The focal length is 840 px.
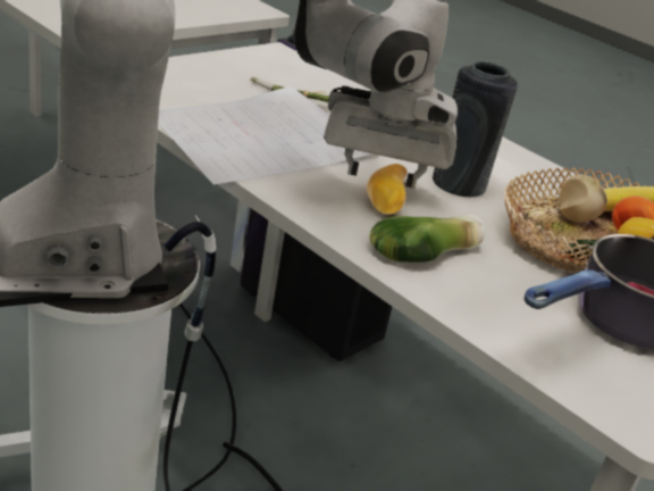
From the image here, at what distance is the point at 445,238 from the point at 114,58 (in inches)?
21.49

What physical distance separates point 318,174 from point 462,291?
350mm

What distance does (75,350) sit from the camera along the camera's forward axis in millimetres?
1048

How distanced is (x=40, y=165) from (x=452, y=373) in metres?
1.500

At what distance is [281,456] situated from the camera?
6.062ft

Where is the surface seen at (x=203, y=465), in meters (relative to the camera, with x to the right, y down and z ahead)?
(-0.260, 0.465, 1.792)

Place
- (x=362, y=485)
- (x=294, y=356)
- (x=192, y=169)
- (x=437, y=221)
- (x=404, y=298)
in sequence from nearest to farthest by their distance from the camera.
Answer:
(x=404, y=298) → (x=437, y=221) → (x=362, y=485) → (x=294, y=356) → (x=192, y=169)

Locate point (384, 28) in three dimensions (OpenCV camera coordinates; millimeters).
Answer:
(75, -283, 1094)

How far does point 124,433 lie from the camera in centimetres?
114.2

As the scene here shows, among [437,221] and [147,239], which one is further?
[437,221]

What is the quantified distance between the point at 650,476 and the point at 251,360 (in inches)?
51.54

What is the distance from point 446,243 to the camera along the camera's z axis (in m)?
1.179

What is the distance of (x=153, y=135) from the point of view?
97.6cm

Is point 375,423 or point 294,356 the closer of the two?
point 375,423

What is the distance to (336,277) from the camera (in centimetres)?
205.0

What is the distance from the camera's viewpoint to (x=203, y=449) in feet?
6.004

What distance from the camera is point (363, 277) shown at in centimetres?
114.6
